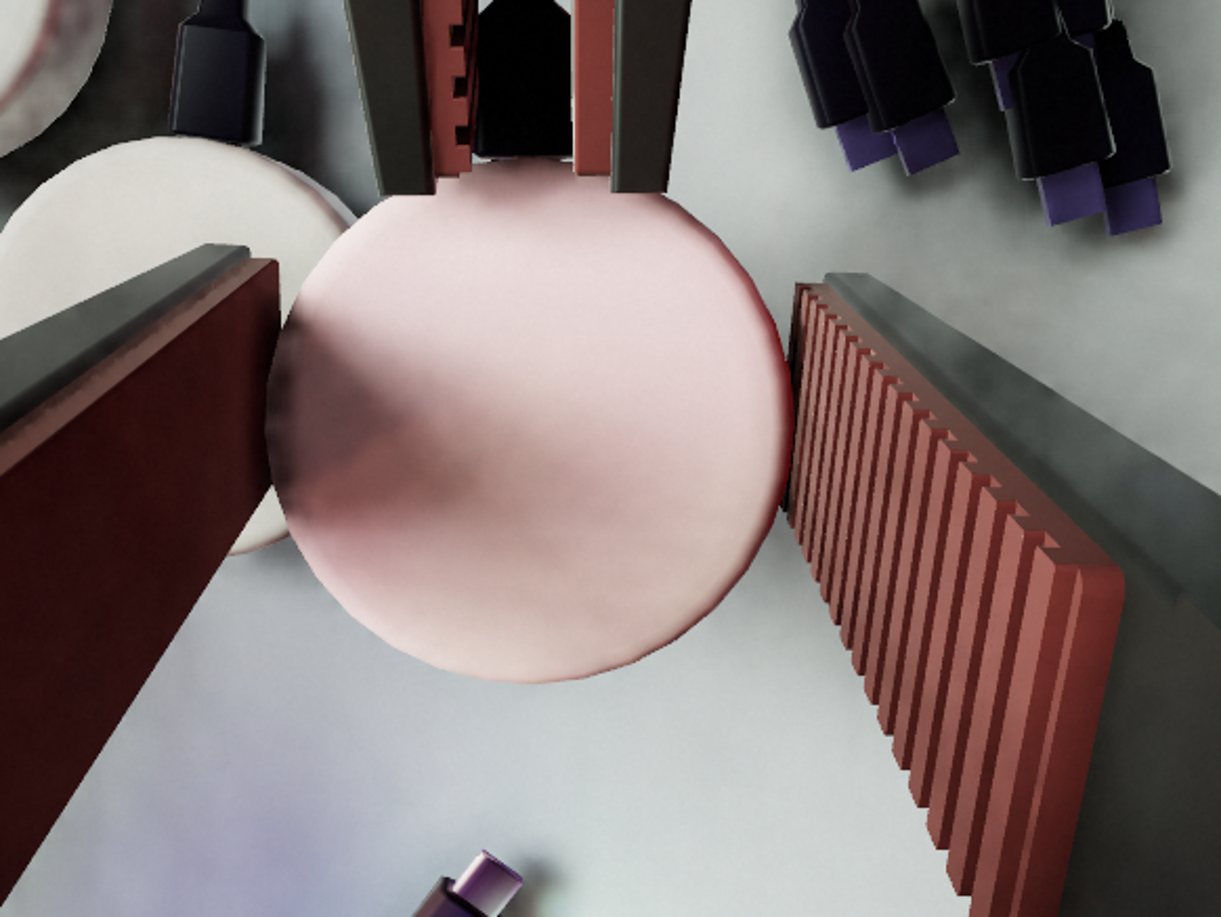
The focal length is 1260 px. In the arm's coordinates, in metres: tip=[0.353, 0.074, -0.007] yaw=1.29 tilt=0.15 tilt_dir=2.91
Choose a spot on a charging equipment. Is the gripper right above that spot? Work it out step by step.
Charging equipment: pixel (1062, 11)
Where the gripper would land: (535, 368)
Offset right in the picture ≈ 0.058 m
Offset up in the picture ≈ 0.042 m
Picture right, in the arm's axes = (cos(yaw), sin(yaw)) = (cos(1.29), sin(1.29)) = (0.277, 0.961)
Picture up, in the arm's axes = (-sin(yaw), cos(yaw)) = (-0.961, 0.277)
Move = offset right · picture right + offset up · picture up = 0.058 · (0.277, 0.961) + 0.042 · (-0.961, 0.277) = (-0.024, 0.067) m
Goal = tip + move = (0.353, 0.074) + (-0.024, 0.067) = (0.329, 0.141) m
Distance to move = √((-0.024)² + 0.067²) = 0.071 m
Lined up (within 0.02 m)? 0.071 ≥ 0.02, so no
